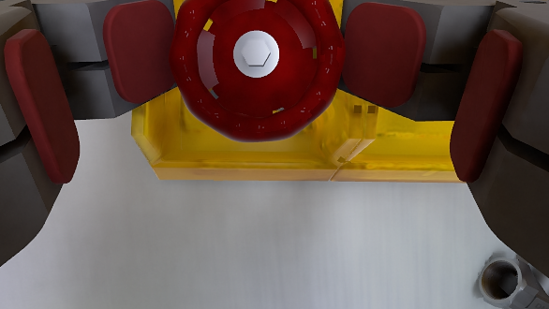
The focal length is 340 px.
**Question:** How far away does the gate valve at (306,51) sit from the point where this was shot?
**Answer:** 0.123 m.

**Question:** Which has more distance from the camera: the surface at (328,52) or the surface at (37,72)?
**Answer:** The surface at (328,52).

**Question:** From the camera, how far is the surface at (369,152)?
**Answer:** 0.265 m.

